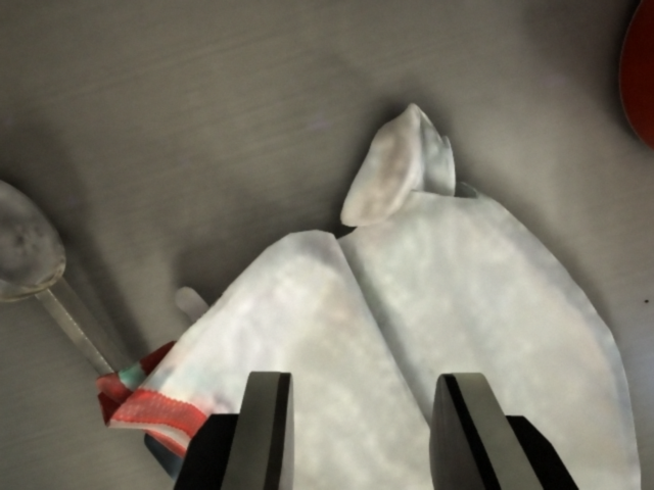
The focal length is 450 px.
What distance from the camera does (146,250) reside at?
0.175 m

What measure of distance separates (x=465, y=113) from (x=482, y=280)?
6.2cm

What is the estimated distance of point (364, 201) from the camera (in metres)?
0.160

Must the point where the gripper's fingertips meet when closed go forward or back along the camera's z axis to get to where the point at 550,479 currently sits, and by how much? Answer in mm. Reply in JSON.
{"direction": "back", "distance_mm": 20}

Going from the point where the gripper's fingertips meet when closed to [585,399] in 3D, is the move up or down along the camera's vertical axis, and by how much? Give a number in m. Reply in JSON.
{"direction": "down", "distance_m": 0.034}

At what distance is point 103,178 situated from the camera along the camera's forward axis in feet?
0.544

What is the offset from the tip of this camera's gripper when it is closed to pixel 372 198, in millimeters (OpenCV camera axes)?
(10, -46, 82)

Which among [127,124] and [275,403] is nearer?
[275,403]

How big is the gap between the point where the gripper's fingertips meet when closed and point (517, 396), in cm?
12.6

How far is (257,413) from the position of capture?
0.202ft

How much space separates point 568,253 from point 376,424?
0.106 meters

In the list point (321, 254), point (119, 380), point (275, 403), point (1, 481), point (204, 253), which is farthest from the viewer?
point (1, 481)

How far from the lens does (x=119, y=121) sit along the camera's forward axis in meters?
0.160

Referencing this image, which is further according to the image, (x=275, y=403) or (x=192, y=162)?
(x=192, y=162)

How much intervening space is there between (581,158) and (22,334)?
0.770 ft

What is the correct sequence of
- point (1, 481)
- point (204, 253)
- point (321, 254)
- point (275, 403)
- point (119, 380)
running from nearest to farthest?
point (275, 403) → point (119, 380) → point (321, 254) → point (204, 253) → point (1, 481)

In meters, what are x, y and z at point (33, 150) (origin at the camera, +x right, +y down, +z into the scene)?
(-0.106, -0.034, 0.161)

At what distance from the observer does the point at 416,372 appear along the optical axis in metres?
0.177

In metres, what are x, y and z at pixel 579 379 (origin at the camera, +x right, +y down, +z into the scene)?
(0.103, 0.055, 0.182)

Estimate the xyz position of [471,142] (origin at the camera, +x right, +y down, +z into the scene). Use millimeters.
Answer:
(55, -39, 170)

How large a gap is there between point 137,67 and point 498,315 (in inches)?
6.21

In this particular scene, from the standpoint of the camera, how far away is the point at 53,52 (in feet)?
0.498

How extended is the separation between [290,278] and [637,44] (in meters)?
0.142

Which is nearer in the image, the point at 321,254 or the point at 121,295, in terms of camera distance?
the point at 321,254

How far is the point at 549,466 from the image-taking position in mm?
59

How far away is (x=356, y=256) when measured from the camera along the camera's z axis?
0.550 ft

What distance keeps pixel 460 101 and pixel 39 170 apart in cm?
15.7
